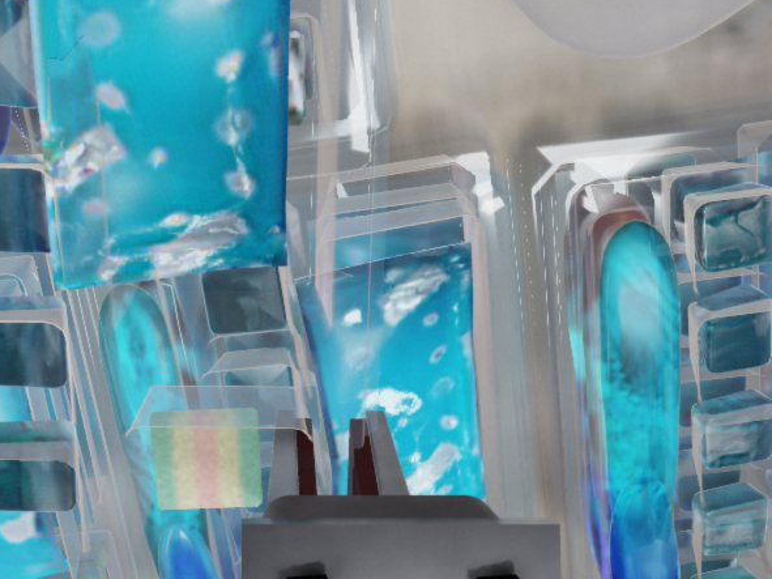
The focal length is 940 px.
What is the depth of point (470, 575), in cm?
7.9
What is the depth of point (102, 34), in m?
0.14
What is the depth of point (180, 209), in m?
0.16
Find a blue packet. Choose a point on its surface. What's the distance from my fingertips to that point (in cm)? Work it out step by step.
Where the fingertips would meet: at (328, 469), depth ≈ 17.8 cm
Blue packet: at (178, 82), depth ≈ 14.6 cm
Forward = object depth - fingertip depth = 14.6 - 17.8 = -3.2 cm
Right of the fingertips ≈ -2.5 cm
Down from the fingertips ≈ -6.9 cm
Straight-line distance = sqrt(forward^2 + right^2 + down^2) = sqrt((-3.2)^2 + (-2.5)^2 + (-6.9)^2) = 8.0 cm
